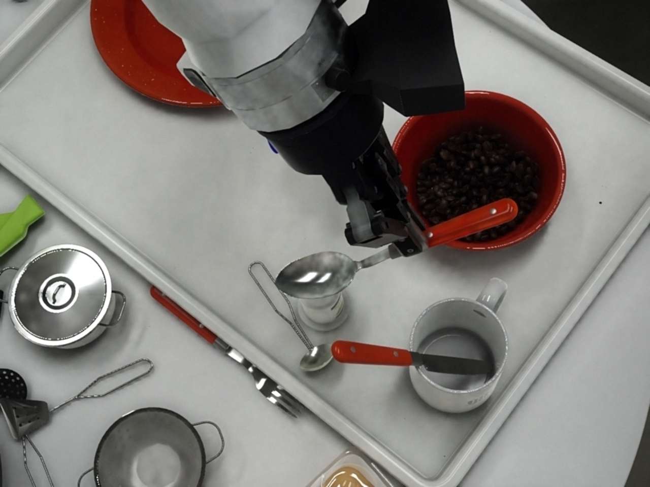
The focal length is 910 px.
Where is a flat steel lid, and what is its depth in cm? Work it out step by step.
Pixel: (47, 304)
Opposite edges: (21, 333), (98, 256)
Span in the image = sqrt((98 - 21)^2 + (333 - 256)^2) = 109 px
True span ≈ 10.0 cm
Depth = focal length * true span / span in the image = 910 * 10.0 / 109 = 83.5 cm
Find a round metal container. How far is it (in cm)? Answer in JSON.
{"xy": [173, 454], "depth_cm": 83.4}
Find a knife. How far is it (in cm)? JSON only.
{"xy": [405, 356], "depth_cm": 72.7}
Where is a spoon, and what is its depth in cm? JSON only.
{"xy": [305, 276], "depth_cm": 72.0}
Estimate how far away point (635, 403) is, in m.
0.820
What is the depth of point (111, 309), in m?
0.879
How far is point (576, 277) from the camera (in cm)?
85.9
